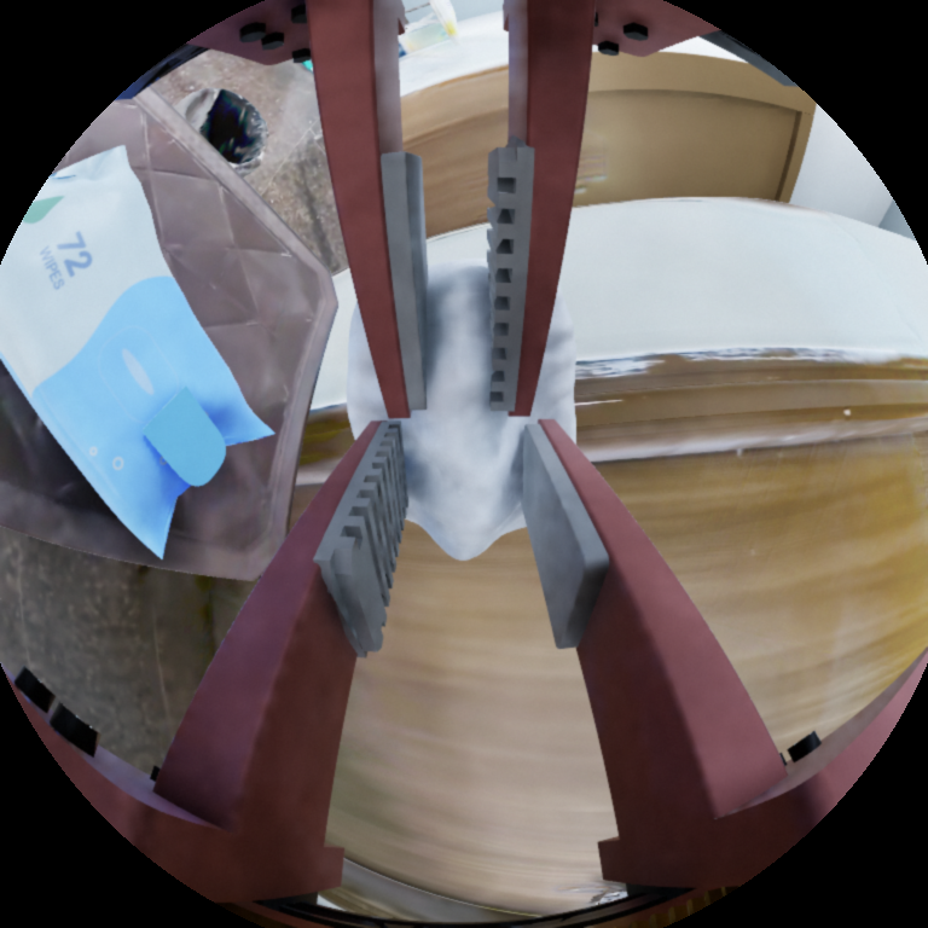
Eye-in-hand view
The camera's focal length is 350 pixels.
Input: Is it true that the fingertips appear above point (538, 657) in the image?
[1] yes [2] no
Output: 1
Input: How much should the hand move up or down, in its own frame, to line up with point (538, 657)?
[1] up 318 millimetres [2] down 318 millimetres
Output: 2
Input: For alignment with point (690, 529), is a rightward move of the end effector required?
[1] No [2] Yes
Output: 2
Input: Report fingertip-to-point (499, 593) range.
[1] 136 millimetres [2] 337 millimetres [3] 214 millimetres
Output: 2
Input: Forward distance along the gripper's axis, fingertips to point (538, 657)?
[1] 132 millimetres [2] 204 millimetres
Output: 1
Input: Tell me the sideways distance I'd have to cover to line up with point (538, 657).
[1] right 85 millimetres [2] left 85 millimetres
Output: 1
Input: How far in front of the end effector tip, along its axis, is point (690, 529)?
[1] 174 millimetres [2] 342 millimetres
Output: 1
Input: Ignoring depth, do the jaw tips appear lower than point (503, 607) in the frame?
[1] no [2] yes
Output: 1
